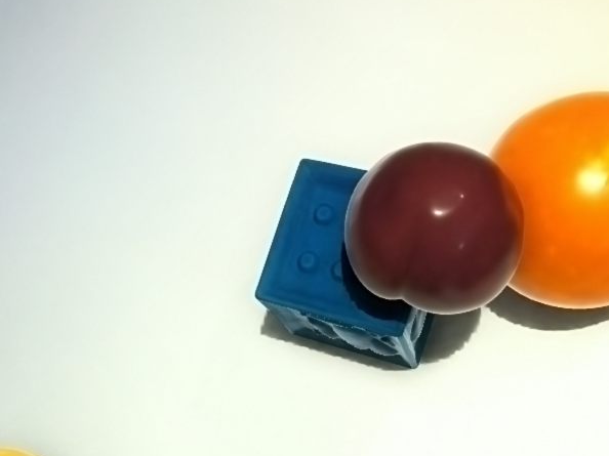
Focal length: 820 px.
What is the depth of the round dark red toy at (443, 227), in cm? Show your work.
True span ~ 5.2 cm
Edges: (350, 198), (521, 252)
Span in pixels = sqrt((521 - 350)**2 + (252 - 198)**2) = 179 px
Depth = focal length * true span / span in pixels = 820 * 5.2 / 179 = 23.8 cm
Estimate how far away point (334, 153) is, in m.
0.353
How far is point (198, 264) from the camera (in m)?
0.363
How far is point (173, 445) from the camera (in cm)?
34.7
